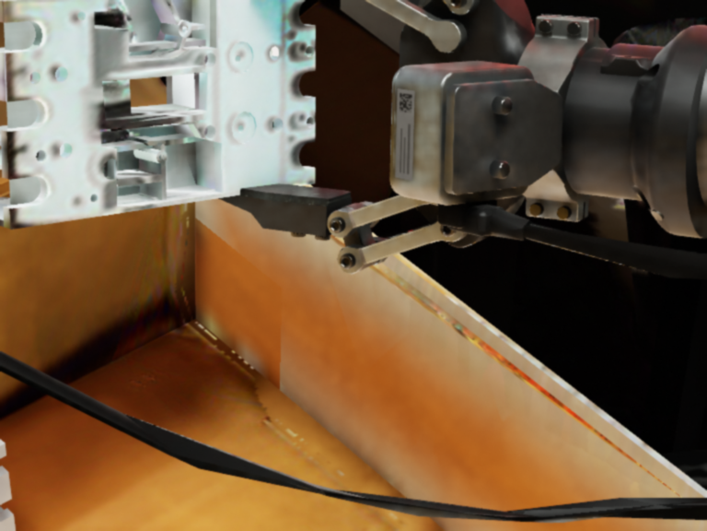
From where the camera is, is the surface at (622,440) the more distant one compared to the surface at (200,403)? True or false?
False
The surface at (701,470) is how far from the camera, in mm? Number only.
1472
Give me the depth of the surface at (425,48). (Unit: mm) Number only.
661
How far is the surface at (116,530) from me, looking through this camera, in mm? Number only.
855
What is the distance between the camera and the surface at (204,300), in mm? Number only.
953
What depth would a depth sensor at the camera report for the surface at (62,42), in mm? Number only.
644
